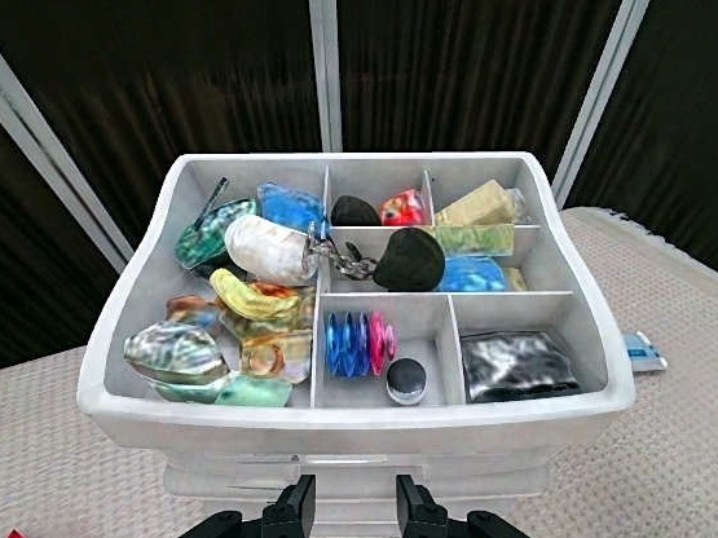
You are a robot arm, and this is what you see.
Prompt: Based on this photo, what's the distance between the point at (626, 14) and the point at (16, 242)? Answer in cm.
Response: distance from the point at (626, 14) to the point at (16, 242) is roughly 106.2 centimetres

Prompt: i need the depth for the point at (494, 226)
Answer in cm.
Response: From where the picture was taken, the point at (494, 226) is about 18.1 centimetres away.

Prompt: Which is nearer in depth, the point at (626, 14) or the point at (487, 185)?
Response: Measured from the camera, the closer of the point at (626, 14) and the point at (487, 185) is the point at (487, 185).

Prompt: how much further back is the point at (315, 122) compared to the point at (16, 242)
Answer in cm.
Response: In this image, the point at (315, 122) is behind the point at (16, 242) by roughly 19.7 centimetres.

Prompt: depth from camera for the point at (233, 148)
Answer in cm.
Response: From the lens, the point at (233, 148) is about 71.5 centimetres away.

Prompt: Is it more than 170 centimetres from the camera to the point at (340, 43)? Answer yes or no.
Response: no

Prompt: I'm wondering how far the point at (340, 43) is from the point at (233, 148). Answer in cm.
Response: As the crow flies, the point at (233, 148) to the point at (340, 43) is 28.3 centimetres.

